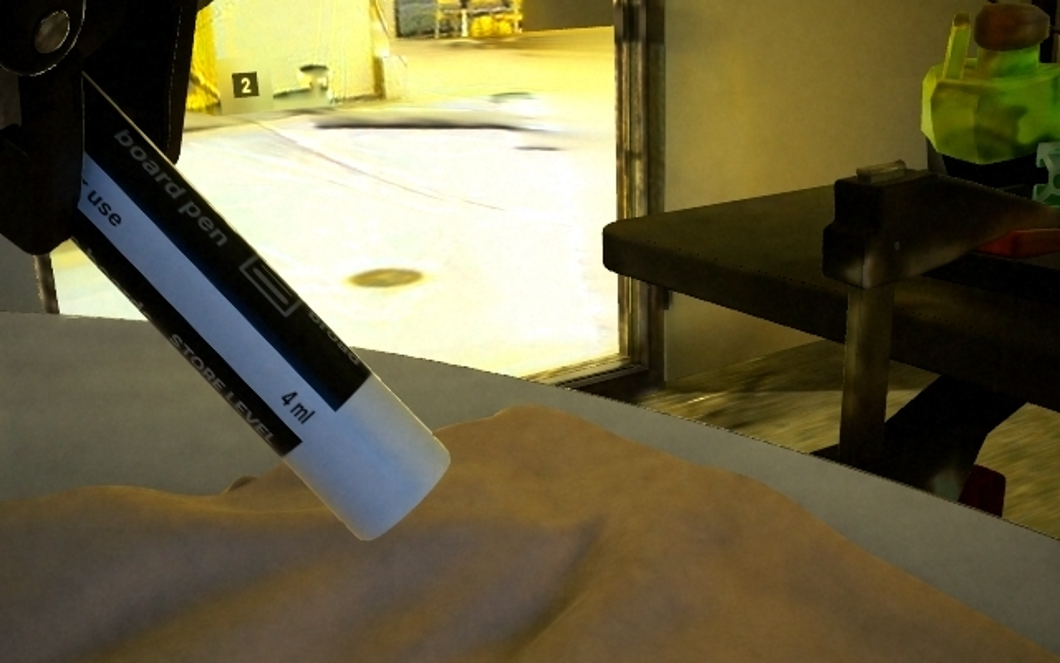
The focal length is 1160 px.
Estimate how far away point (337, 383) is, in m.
0.163
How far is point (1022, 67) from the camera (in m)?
0.548
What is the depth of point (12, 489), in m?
0.328
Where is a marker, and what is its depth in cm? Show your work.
Pixel: (113, 222)
Edge pixels: (181, 354), (272, 266)
Span in pixels = √((272 - 181)² + (354 - 266)²) = 127 px
Actual span ≈ 1.8 cm
Distance = focal length × actual span / span in pixels = 1160 × 1.8 / 127 = 16.4 cm
